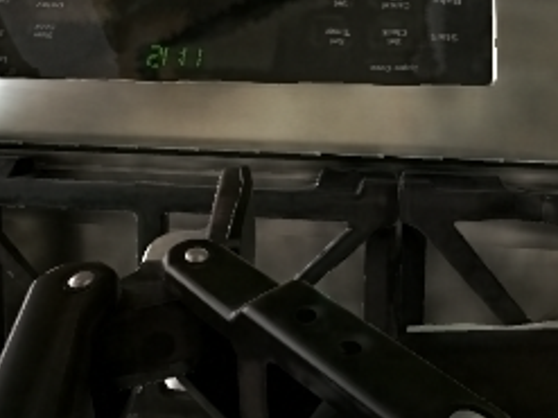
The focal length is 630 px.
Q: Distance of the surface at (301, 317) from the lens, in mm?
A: 91 mm
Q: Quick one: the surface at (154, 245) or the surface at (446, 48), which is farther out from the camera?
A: The surface at (446, 48)
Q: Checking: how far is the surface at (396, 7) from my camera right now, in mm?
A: 283 mm
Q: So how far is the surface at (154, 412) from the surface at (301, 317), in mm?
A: 234 mm
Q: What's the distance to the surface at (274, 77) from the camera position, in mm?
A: 288 mm
